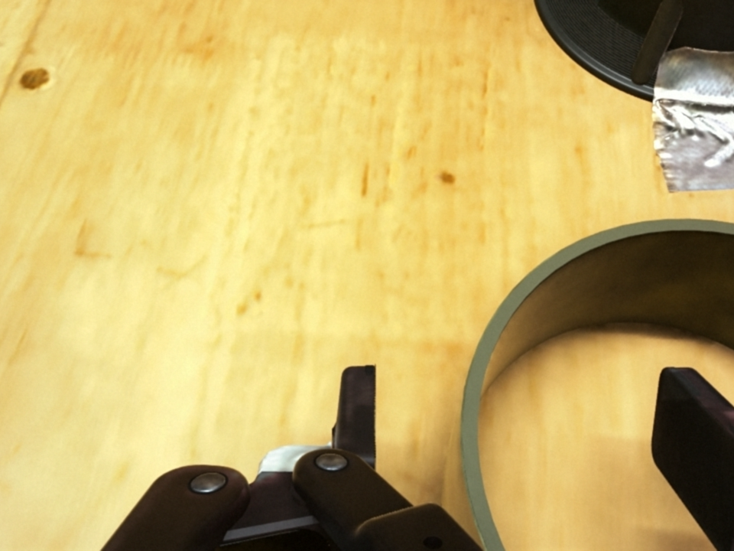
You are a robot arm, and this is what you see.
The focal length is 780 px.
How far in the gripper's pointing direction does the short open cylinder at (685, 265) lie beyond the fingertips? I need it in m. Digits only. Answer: 0.018
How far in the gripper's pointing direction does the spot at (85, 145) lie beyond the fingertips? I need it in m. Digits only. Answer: 0.083
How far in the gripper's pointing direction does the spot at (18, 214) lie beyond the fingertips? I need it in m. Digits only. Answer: 0.065
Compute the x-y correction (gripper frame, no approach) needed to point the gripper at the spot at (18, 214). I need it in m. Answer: 0.130 left, 0.026 up
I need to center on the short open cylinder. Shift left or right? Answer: right
